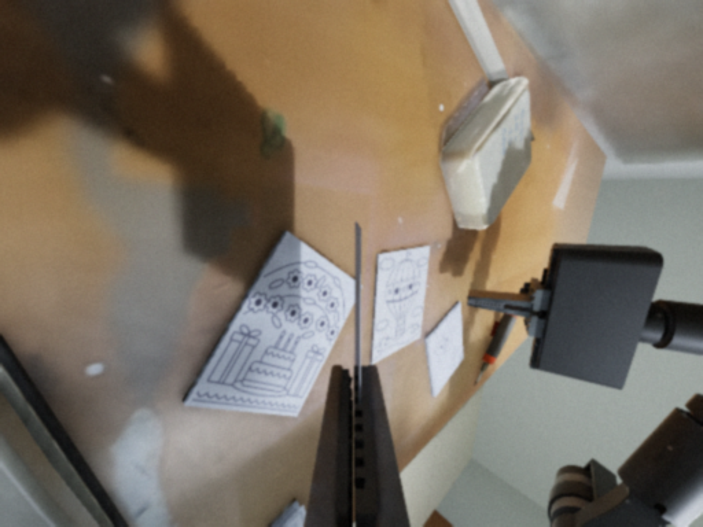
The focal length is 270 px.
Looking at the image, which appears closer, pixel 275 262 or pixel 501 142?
pixel 275 262

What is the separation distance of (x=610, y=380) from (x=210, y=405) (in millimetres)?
370

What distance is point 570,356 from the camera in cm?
28.8

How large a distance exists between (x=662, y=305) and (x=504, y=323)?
11.16 inches

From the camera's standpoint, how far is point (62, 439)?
0.407 feet

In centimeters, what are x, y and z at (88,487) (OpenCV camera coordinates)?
(-13.0, 11.1, 13.4)

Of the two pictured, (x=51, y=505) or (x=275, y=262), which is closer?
(x=51, y=505)

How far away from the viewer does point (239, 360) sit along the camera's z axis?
0.18m

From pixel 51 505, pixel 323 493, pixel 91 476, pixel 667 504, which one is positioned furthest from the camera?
pixel 667 504

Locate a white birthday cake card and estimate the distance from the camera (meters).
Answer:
[269, 335], 0.191 meters

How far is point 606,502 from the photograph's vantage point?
332mm

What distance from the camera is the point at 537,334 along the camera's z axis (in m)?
0.30

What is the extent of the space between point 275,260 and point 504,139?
29.7 cm

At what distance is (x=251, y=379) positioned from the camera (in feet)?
0.62

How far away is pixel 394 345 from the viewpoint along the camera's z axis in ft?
1.02

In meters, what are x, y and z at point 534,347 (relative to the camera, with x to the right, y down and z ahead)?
(0.208, 0.096, 0.308)

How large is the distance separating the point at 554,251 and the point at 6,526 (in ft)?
1.27

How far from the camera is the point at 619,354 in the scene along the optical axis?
268mm

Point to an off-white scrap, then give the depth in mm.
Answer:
(562,199), 765 mm
